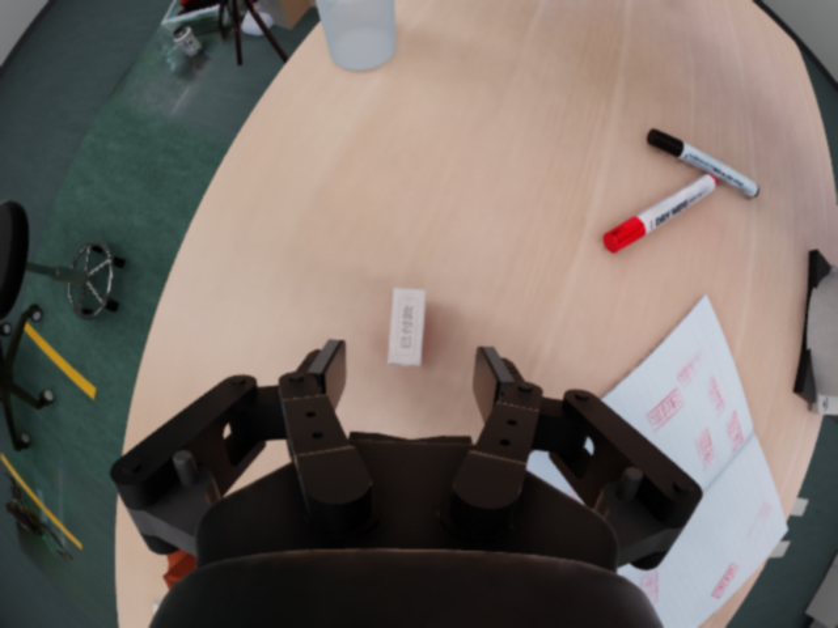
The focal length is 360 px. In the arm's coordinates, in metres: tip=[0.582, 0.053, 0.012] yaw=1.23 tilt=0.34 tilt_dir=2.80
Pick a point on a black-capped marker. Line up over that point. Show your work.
Black-capped marker: at (716, 165)
Spot straight below the gripper: (410, 365)
Gap right in the image ≈ 0.265 m
Gap up in the image ≈ 0.170 m
Image right, in the arm's axes = (cos(yaw), sin(yaw)) = (cos(1.23), sin(1.23)) = (0.334, 0.942)
Image up, in the arm's axes = (-sin(yaw), cos(yaw)) = (-0.942, 0.334)
Move = gap right * image right + gap up * image up = 0.265 * (0.334, 0.942) + 0.170 * (-0.942, 0.334) = (-0.072, 0.306) m
Target = tip + move = (0.582, 0.053) + (-0.072, 0.306) = (0.510, 0.359) m
Length of the move = sqrt((-0.072)^2 + 0.306^2) = 0.314 m
Lined up before moving (within 0.02 m)? 0.314 >= 0.02, so no
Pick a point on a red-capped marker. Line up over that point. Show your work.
Red-capped marker: at (697, 192)
Spot straight below the gripper: (410, 365)
Gap right in the image ≈ 0.227 m
Gap up in the image ≈ 0.135 m
Image right, in the arm's axes = (cos(yaw), sin(yaw)) = (cos(1.23), sin(1.23)) = (0.334, 0.942)
Image up, in the arm's axes = (-sin(yaw), cos(yaw)) = (-0.942, 0.334)
Move = gap right * image right + gap up * image up = 0.227 * (0.334, 0.942) + 0.135 * (-0.942, 0.334) = (-0.051, 0.259) m
Target = tip + move = (0.582, 0.053) + (-0.051, 0.259) = (0.531, 0.312) m
Length of the move = sqrt((-0.051)^2 + 0.259^2) = 0.264 m
Lined up before moving (within 0.02 m)? 0.264 >= 0.02, so no
